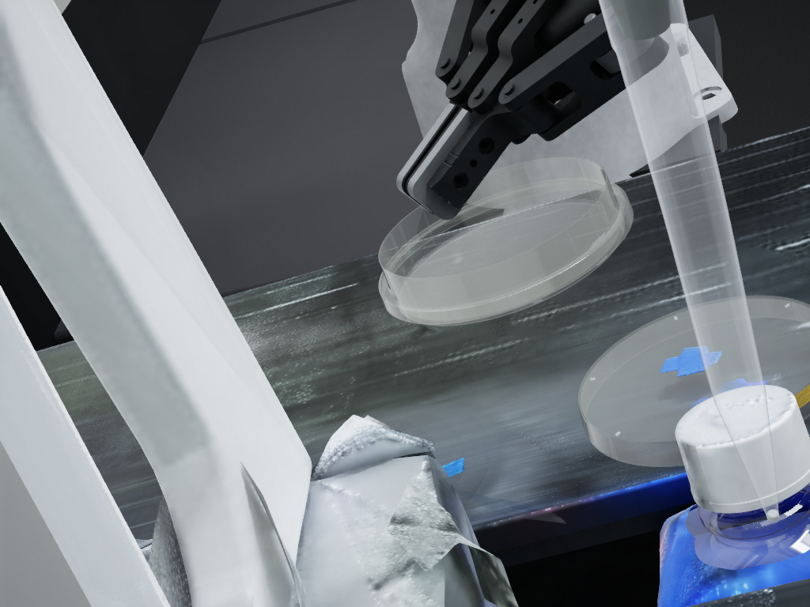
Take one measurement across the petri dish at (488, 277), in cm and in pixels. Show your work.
Actual size ≈ 9.3 cm
Edges: (382, 301), (619, 186)
Apparent size = √((619 - 382)² + (301 - 186)²) = 263 px
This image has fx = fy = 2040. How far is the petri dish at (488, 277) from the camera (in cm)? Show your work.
Distance = focal length · actual size / apparent size = 2040 · 9.3 / 263 = 72.1 cm
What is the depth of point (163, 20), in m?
1.929
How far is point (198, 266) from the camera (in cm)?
48.8
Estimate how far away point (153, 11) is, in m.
1.908
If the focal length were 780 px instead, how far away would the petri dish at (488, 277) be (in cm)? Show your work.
Distance = focal length · actual size / apparent size = 780 · 9.3 / 263 = 27.6 cm
